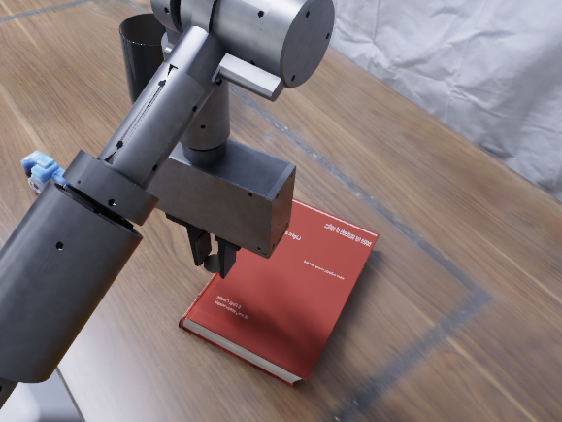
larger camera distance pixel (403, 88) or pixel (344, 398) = Pixel (403, 88).
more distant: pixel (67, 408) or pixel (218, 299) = Pixel (67, 408).
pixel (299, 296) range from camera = 59 centimetres.
